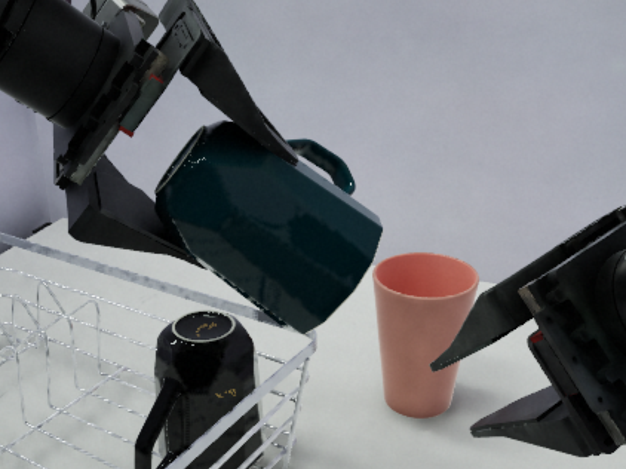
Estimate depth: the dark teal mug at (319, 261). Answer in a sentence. The dark teal mug at (319, 261) sits about 0.403 meters away.
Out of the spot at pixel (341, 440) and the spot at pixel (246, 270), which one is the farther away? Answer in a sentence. The spot at pixel (341, 440) is the more distant one.
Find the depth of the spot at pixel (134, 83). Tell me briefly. About 0.372 meters.
